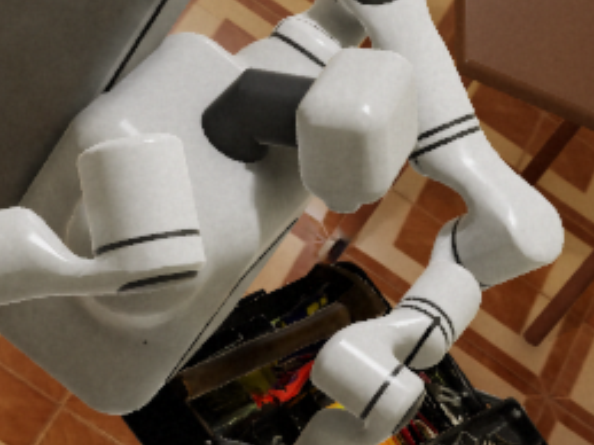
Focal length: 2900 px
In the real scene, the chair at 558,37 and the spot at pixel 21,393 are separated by 1.0 metres, point to point.
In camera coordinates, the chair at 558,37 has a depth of 4.2 metres.
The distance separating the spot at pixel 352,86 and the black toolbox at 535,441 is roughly 0.7 metres.
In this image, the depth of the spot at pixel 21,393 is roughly 3.9 metres.
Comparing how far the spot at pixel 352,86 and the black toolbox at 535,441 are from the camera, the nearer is the spot at pixel 352,86.
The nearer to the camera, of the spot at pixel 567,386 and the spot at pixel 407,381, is the spot at pixel 407,381.
